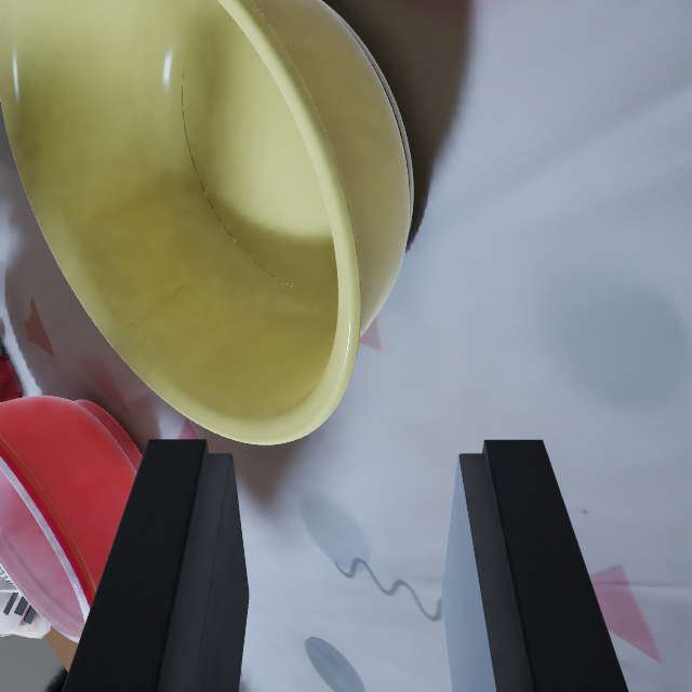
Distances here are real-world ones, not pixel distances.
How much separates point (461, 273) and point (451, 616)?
9.4 centimetres

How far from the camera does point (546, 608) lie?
0.072 meters

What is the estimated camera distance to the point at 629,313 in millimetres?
150

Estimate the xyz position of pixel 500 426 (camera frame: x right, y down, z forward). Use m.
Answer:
(0.036, 0.019, 0.188)

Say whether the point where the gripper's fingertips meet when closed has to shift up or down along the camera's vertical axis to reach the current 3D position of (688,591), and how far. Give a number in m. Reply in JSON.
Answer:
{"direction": "down", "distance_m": 0.031}

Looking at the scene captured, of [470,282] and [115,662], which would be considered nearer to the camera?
[115,662]

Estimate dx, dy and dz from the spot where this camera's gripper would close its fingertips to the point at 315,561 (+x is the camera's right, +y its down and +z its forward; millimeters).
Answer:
(-11, 55, 187)

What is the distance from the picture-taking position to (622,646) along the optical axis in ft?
0.636

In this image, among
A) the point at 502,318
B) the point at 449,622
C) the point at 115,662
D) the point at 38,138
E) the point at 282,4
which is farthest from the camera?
the point at 38,138

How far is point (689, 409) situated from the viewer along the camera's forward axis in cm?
15.1

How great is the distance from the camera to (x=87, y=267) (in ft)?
0.705

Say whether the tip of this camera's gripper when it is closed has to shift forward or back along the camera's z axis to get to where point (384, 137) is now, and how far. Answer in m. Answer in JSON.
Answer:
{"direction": "forward", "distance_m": 0.054}

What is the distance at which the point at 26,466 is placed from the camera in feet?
1.005

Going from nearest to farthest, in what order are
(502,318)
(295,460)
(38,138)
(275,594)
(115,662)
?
(115,662)
(502,318)
(38,138)
(295,460)
(275,594)

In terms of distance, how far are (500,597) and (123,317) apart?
0.162m

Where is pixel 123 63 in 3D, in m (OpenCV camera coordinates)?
(-0.056, -0.071, 0.201)

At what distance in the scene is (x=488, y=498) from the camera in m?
0.084

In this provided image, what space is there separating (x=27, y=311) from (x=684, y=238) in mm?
309

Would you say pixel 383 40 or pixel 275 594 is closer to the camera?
pixel 383 40

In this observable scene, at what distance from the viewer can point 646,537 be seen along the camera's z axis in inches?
6.81

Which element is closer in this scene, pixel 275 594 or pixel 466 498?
pixel 466 498

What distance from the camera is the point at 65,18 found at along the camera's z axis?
7.12 inches

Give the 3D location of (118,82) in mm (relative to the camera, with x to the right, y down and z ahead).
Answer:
(-58, -67, 204)

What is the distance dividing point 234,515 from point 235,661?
0.017 metres

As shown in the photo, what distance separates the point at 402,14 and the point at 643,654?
0.507 ft

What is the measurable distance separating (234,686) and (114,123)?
0.162 metres

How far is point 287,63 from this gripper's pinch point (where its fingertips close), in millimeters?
72
